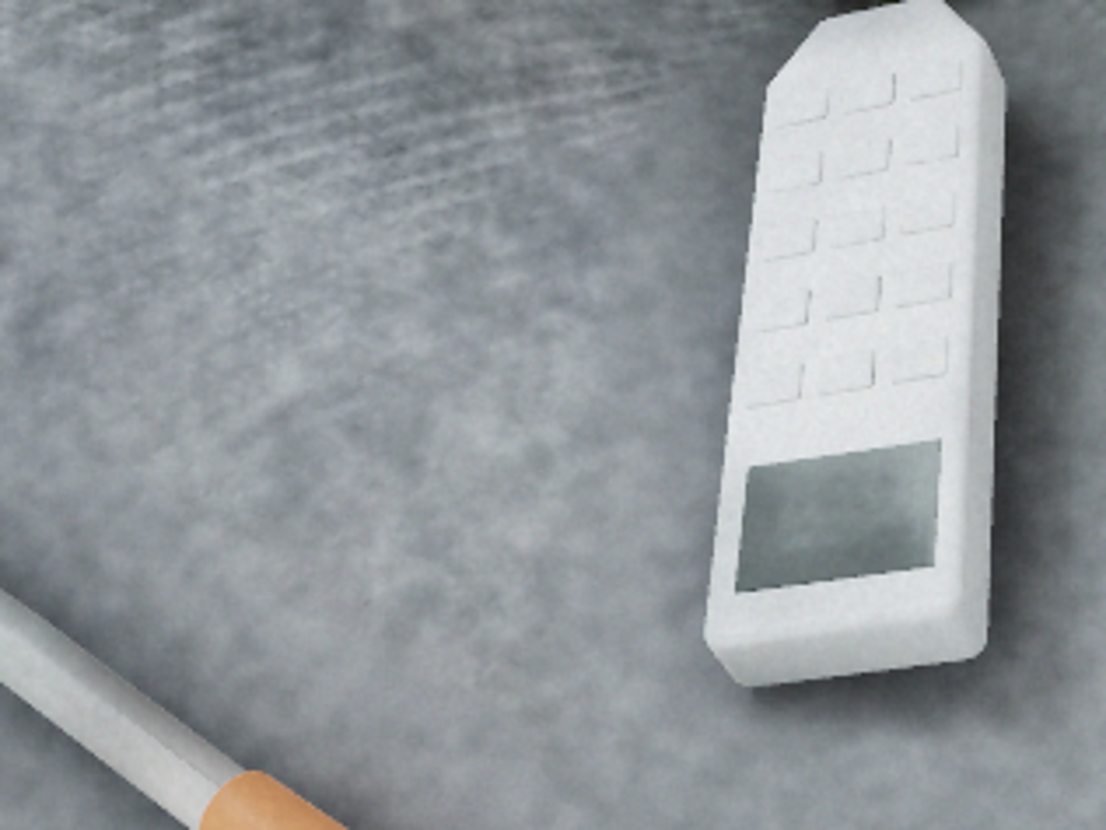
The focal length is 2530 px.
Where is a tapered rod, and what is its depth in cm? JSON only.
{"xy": [190, 768], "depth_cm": 40.3}
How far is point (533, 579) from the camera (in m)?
0.43
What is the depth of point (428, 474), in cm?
44.4
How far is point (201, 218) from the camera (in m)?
0.48
